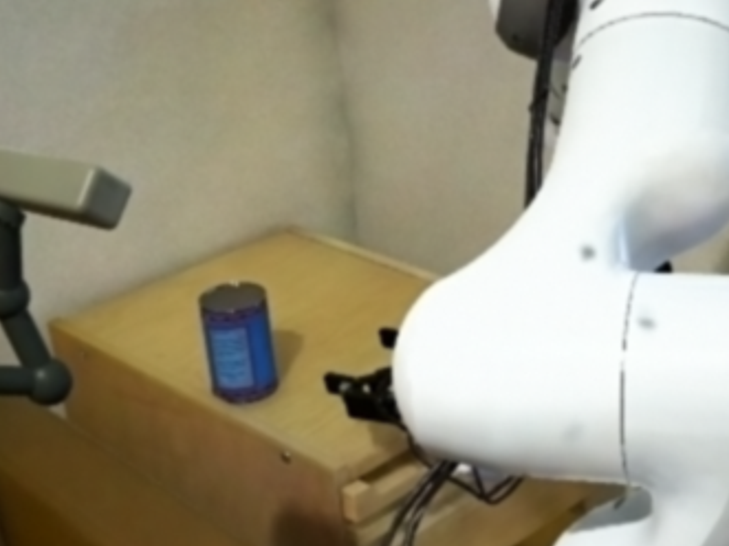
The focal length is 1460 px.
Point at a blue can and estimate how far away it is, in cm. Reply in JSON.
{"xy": [234, 344], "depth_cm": 158.0}
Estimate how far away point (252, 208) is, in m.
2.01
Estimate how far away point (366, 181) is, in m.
2.08
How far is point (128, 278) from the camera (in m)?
1.91
